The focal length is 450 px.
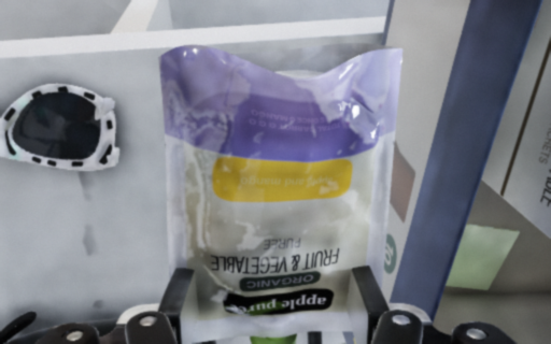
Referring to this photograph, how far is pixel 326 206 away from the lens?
147 mm

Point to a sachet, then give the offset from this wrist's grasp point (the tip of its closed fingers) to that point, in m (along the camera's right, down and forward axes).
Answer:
(251,140), offset (-0.006, -0.051, -0.046)

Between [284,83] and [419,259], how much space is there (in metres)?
0.107

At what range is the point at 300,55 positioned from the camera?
14.7cm

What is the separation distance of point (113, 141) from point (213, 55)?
138 mm

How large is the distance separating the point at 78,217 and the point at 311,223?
0.606 ft

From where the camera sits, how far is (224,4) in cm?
40.9

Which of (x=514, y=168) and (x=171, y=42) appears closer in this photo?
(x=514, y=168)

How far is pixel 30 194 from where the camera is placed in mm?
263

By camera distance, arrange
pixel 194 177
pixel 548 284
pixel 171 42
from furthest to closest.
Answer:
1. pixel 548 284
2. pixel 171 42
3. pixel 194 177

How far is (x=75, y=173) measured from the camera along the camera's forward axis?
260 millimetres

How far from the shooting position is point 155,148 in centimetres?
25.9

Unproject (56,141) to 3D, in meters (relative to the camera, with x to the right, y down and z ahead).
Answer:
(-0.112, -0.016, 0.232)

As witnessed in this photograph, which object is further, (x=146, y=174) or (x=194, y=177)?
(x=146, y=174)

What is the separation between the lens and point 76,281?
0.303 metres

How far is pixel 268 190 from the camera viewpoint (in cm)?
13.9

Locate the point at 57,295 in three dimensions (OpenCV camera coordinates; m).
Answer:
(-0.148, 0.083, 0.307)

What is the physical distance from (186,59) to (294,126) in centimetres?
3.5
